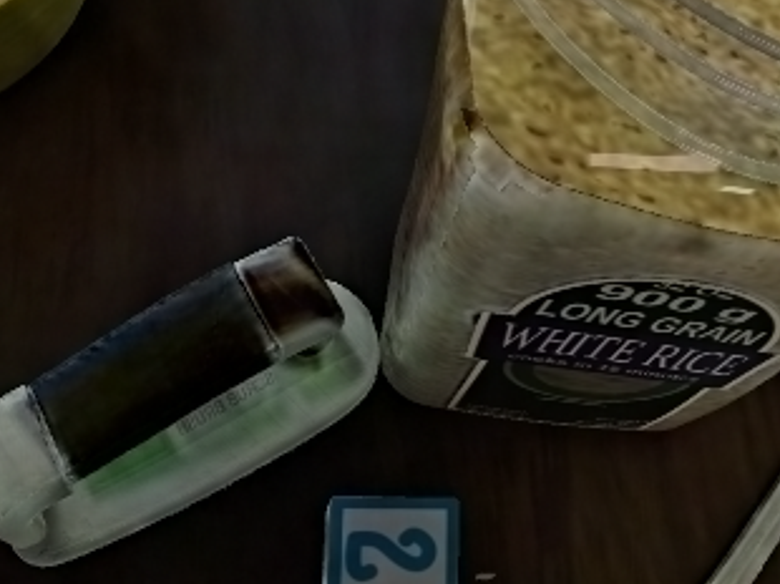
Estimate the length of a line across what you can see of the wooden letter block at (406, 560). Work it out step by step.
True size ≈ 3.0 cm
Edge pixels: (324, 560), (457, 560)
Size in the image = 457 - 324 = 133 px
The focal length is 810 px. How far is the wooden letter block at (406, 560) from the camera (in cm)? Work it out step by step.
Distance = focal length · true size / size in the image = 810 · 3.0 / 133 = 18.3 cm
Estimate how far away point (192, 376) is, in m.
0.161
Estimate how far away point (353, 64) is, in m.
0.268
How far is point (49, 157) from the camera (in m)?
0.254
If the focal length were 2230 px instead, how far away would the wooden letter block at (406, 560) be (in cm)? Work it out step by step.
Distance = focal length · true size / size in the image = 2230 · 3.0 / 133 = 50.3 cm
